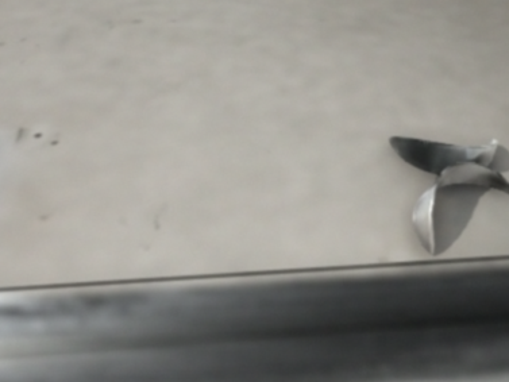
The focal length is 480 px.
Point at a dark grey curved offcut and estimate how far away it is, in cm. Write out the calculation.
Location: (431, 161)
Edges: (397, 155), (492, 158)
Size in the image = sqrt((492 - 397)^2 + (158 - 155)^2) = 95 px
Real size ≈ 4.8 cm
Distance from the camera = focal length * real size / size in the image = 480 * 4.8 / 95 = 24.3 cm
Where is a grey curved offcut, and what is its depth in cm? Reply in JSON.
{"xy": [479, 173], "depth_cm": 23.8}
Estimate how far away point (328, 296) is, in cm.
13.5
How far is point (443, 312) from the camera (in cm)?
13.2
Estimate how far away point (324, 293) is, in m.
0.136
